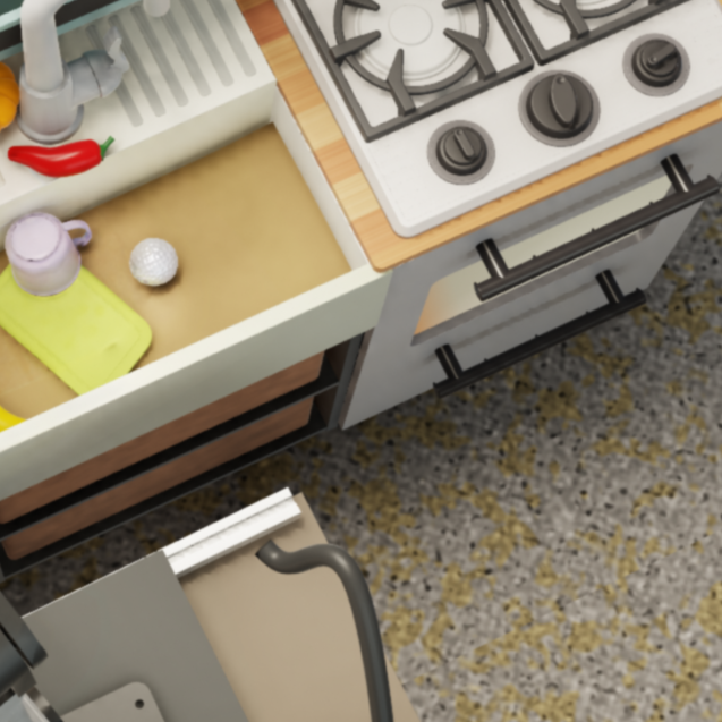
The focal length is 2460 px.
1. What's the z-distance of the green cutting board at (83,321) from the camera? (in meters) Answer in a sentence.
The z-distance from the camera to the green cutting board at (83,321) is 1.80 metres.
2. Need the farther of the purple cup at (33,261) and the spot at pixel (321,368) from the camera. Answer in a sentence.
Given the purple cup at (33,261) and the spot at pixel (321,368), the farther one from the lens is the spot at pixel (321,368).
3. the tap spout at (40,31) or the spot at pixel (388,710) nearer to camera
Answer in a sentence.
Of the tap spout at (40,31) and the spot at pixel (388,710), the one in front from the camera's view is the spot at pixel (388,710).
